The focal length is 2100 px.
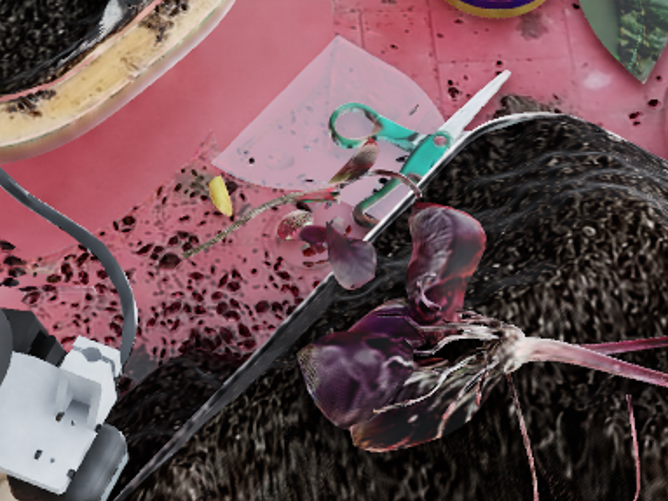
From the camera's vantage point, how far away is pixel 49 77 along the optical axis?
1187 millimetres

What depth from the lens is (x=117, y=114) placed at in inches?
51.07

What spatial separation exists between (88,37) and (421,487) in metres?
0.335

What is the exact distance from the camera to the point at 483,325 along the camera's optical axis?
1.041 metres

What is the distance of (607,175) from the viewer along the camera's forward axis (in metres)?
1.132

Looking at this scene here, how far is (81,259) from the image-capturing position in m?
1.234

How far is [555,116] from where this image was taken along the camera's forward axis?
1211mm

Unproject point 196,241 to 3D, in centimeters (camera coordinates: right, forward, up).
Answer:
(-8.2, 124.7, 0.5)

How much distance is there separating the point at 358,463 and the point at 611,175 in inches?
8.41

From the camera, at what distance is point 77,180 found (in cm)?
126.8

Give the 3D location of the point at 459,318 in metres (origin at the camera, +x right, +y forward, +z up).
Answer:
(0.062, 1.040, -0.034)

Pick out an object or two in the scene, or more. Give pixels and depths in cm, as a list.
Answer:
- translucent sheet (330, 81): 131.9 cm
- uprooted purple plant (374, 379): 103.0 cm

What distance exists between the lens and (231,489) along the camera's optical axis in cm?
105.1
